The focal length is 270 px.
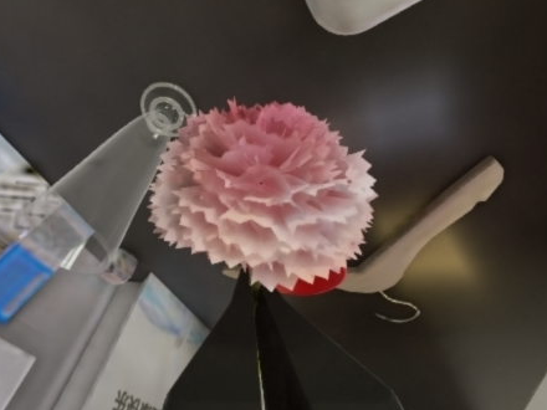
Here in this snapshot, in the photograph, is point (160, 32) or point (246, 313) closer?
point (246, 313)

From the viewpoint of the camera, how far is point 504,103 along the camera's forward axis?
22.0 cm

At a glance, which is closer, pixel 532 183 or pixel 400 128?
pixel 400 128

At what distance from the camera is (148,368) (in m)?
0.384

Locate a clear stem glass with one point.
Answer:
[110,182]

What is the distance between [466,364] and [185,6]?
637 mm

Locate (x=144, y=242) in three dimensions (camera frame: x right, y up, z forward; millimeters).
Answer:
(-186, -52, 365)

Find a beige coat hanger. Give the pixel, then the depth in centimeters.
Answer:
(399, 251), 33.0 centimeters

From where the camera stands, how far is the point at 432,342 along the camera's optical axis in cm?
48.8

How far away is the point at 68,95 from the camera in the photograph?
0.698ft

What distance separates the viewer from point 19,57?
18.9 cm

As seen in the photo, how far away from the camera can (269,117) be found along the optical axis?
6.8 centimetres

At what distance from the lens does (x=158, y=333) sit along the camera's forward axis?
1.354ft

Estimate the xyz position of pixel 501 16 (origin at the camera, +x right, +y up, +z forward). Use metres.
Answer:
(0.135, 0.117, 0.181)

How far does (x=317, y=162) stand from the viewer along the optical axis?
0.063m

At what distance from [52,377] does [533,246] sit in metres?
0.559

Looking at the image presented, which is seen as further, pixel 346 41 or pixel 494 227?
pixel 494 227

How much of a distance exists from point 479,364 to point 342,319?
23.1 cm

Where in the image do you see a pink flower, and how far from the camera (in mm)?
[231,148], 63 mm

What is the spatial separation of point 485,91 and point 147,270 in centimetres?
44.3
